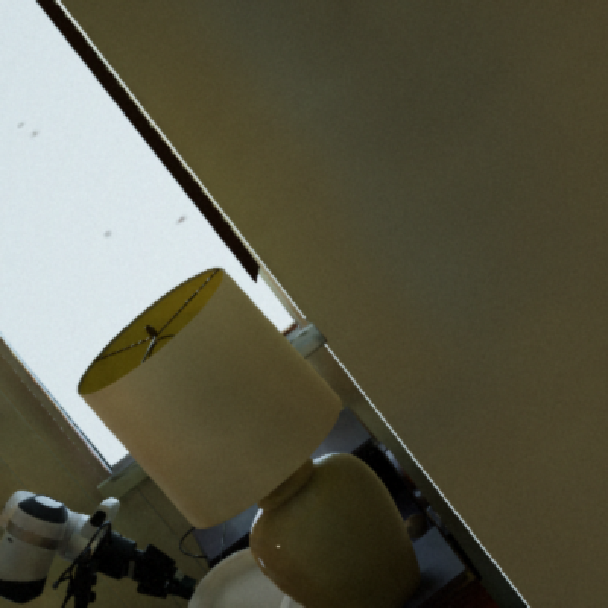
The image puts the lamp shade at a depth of 11.8 ft.
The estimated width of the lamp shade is 0.9 ft.
